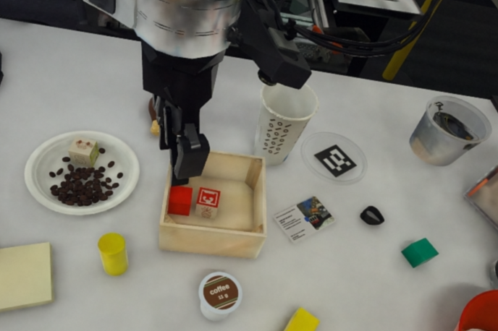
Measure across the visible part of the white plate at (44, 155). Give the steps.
Real span ≈ 15.0 cm
Edges: (24, 173), (139, 173)
Span in the image = 139 − 24 = 115 px
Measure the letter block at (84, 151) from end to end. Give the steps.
Real span ≈ 4.4 cm
Edges: (68, 148), (98, 155)
Span in the image = √((98 − 68)² + (155 − 148)²) = 31 px
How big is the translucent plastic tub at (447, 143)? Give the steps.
Real span ≈ 12.4 cm
Edges: (435, 166), (467, 101)
Span in the image = √((467 − 435)² + (166 − 101)²) = 72 px
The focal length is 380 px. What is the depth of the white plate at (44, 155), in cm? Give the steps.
Distance from the camera = focal length × real span ÷ span in the image = 380 × 15.0 ÷ 115 = 49.6 cm
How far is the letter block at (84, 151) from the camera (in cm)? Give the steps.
Distance from the camera = focal length × real span ÷ span in the image = 380 × 4.4 ÷ 31 = 53.9 cm
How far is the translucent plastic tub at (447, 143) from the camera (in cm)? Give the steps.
Distance from the camera = focal length × real span ÷ span in the image = 380 × 12.4 ÷ 72 = 65.4 cm
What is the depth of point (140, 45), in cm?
72.3
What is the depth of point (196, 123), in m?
0.365
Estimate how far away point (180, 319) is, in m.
0.453
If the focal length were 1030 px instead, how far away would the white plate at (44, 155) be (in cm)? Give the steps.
Distance from the camera = focal length × real span ÷ span in the image = 1030 × 15.0 ÷ 115 = 134.3 cm
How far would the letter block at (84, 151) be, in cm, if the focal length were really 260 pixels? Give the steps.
Distance from the camera = focal length × real span ÷ span in the image = 260 × 4.4 ÷ 31 = 36.9 cm
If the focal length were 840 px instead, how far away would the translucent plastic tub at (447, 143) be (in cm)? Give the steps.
Distance from the camera = focal length × real span ÷ span in the image = 840 × 12.4 ÷ 72 = 144.7 cm
